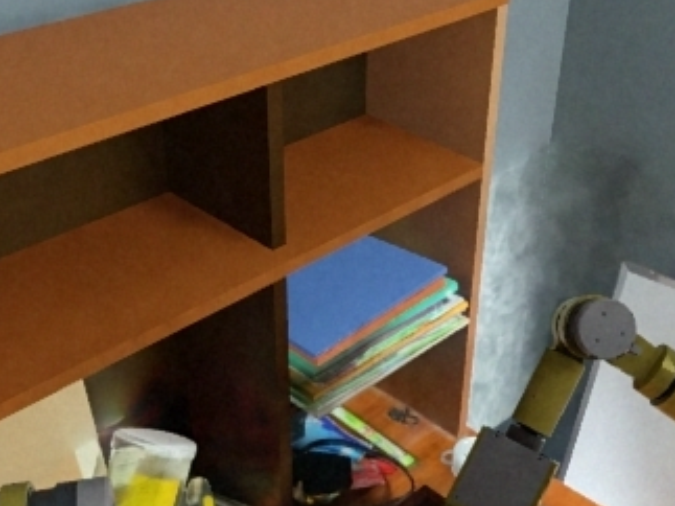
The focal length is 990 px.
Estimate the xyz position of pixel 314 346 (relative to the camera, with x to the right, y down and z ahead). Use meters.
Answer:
(-0.025, 0.108, 1.149)

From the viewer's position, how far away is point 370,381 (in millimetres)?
1206

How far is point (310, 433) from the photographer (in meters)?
1.418

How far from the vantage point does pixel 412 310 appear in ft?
4.083

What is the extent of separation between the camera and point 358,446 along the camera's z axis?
1.350 meters

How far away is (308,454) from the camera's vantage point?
133.4cm

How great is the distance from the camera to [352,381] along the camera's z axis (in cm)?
118.4

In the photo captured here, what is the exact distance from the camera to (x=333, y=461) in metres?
1.335

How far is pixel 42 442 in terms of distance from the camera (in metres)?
1.120

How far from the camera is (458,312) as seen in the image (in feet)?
4.250
